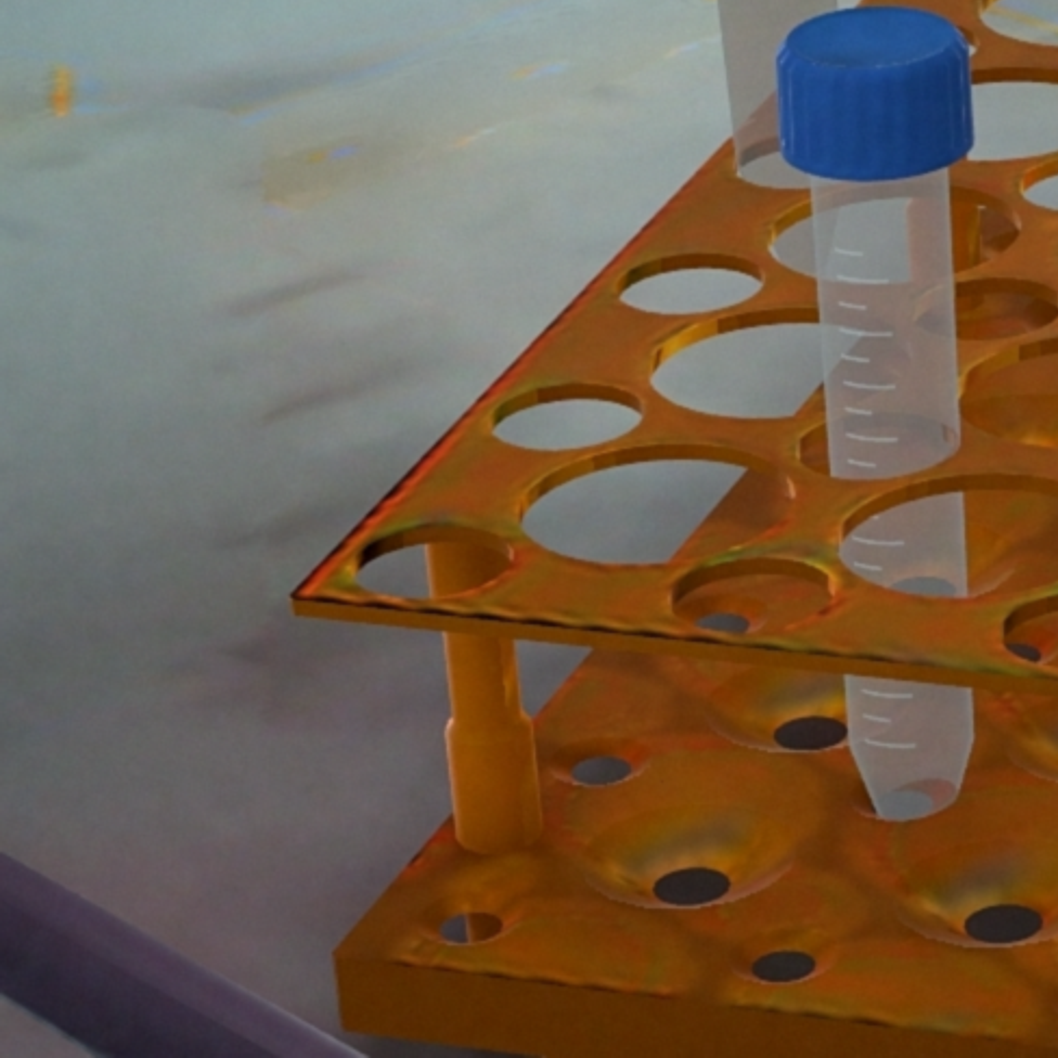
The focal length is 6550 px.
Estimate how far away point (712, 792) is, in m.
0.758
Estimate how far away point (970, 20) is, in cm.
85.2
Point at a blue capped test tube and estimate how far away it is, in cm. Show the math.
Pixel: (872, 291)
Endpoints: (819, 327), (955, 321)
Span in the image = √((955 - 819)² + (327 - 321)²) = 136 px
Physical span ≈ 1.5 cm
Depth = focal length × physical span / span in the image = 6550 × 1.5 / 136 = 72.2 cm
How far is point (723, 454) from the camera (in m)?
0.738
